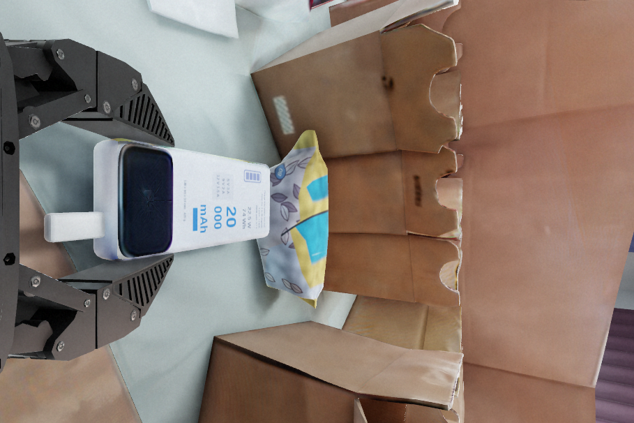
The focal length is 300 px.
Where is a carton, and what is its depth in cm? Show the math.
Position in the image: (333, 82)
Opposite edges: (271, 131), (457, 60)
Size in the image = sqrt((457 - 271)^2 + (131 - 60)^2) = 199 px
Actual size: about 19.2 cm
Depth = focal length * actual size / size in the image = 300 * 19.2 / 199 = 28.9 cm
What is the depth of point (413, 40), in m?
0.242
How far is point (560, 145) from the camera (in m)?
0.446
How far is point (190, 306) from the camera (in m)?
0.260
